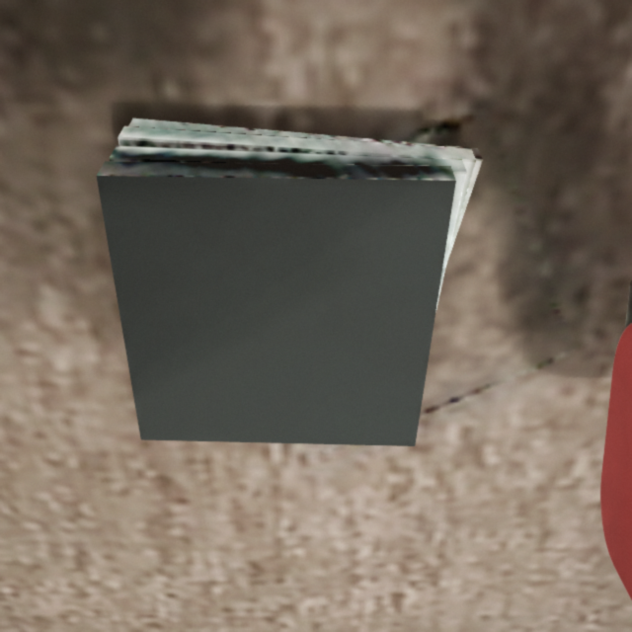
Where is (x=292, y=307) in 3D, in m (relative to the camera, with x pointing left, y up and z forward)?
(0.003, 0.001, 0.102)

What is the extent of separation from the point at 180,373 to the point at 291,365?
17 mm

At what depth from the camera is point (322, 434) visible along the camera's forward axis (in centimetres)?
11.7

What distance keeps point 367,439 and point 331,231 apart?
4.0cm

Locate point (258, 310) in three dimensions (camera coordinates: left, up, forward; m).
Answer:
(0.008, 0.001, 0.102)

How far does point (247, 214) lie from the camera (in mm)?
93

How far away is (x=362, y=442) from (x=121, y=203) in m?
0.055

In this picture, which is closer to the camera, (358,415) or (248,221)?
(248,221)

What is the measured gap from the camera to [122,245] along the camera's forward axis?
9.6 centimetres

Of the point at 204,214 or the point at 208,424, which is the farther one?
the point at 208,424

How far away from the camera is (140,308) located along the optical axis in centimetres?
10.2

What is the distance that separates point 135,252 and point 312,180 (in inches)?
1.04

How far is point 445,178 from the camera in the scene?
0.091m

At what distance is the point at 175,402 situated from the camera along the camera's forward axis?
0.113 meters

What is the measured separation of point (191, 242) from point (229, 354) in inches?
0.78

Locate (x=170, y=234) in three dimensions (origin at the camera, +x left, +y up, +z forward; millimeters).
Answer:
(20, 11, 95)

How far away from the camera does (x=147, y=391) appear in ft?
0.366

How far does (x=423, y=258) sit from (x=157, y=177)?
3.7cm

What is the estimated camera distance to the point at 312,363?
4.27 inches

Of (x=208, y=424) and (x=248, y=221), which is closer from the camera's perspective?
(x=248, y=221)

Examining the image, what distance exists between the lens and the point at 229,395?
0.368 feet
